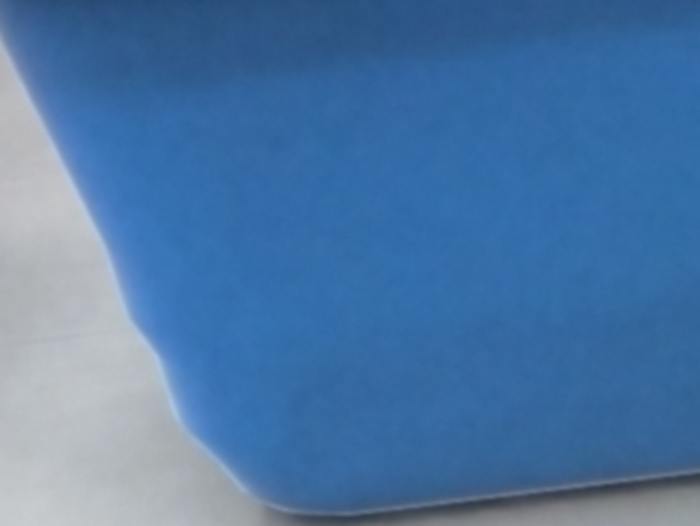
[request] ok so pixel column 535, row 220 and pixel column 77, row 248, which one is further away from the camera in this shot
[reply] Pixel column 77, row 248.
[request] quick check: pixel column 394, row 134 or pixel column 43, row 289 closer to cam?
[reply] Pixel column 394, row 134.
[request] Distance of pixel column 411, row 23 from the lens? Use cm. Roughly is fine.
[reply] 52 cm.
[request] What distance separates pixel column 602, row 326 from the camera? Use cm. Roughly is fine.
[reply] 53 cm.
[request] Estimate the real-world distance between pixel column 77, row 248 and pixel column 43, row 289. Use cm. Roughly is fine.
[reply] 1 cm.
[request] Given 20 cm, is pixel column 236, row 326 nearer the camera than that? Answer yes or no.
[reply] No.
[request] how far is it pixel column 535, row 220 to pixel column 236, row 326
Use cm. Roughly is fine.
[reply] 3 cm.
